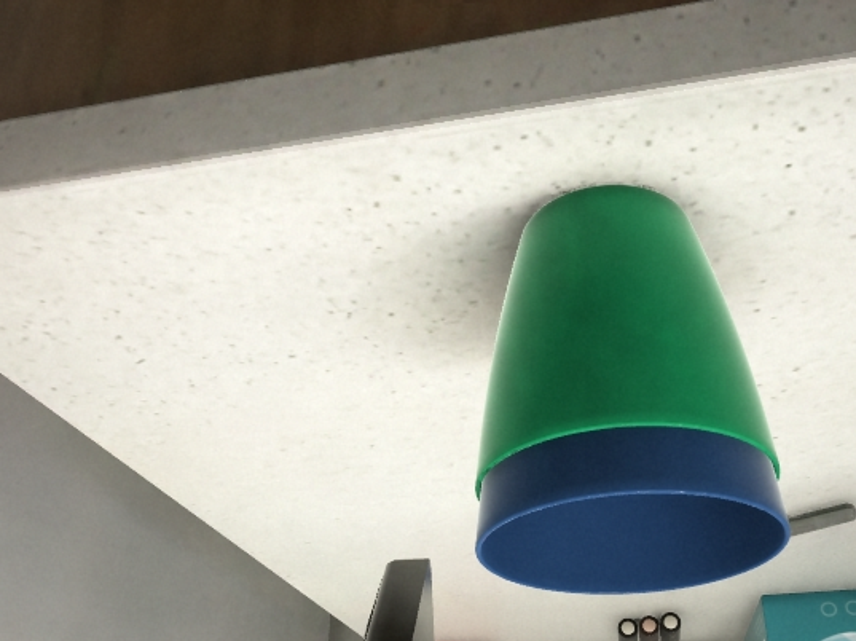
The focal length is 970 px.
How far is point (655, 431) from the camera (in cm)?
21.5
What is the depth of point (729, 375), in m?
0.232
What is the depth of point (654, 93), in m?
0.238
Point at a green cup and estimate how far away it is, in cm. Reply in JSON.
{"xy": [609, 313], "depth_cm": 23.3}
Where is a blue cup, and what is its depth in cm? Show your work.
Location: (555, 496)
Edge pixels: (478, 521), (782, 499)
Size in pixels = sqrt((782 - 478)^2 + (521 - 499)^2) = 305 px
Actual size: about 7.1 cm
Depth = focal length * actual size / size in pixels = 970 * 7.1 / 305 = 22.6 cm
